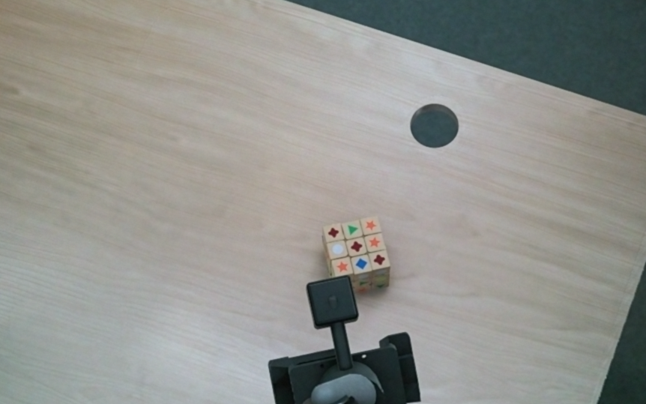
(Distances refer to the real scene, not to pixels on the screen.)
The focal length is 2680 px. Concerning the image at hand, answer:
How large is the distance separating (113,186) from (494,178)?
392 millimetres

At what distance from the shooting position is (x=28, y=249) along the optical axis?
8.991 feet

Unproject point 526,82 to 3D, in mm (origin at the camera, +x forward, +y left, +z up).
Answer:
(2805, -213, 124)

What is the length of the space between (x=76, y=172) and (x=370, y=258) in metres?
0.332

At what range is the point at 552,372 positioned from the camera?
8.793ft

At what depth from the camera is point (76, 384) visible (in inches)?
105.63

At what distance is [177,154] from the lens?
278.0 centimetres

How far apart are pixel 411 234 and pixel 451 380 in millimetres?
162

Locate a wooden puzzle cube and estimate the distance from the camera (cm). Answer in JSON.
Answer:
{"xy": [365, 270], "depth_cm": 266.5}

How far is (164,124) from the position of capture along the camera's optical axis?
9.165 feet

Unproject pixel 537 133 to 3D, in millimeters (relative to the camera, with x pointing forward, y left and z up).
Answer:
(2783, -222, 71)

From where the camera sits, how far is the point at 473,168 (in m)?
2.768

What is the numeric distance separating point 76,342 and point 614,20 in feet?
3.815

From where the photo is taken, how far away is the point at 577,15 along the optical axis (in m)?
3.598

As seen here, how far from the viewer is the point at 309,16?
2839 mm
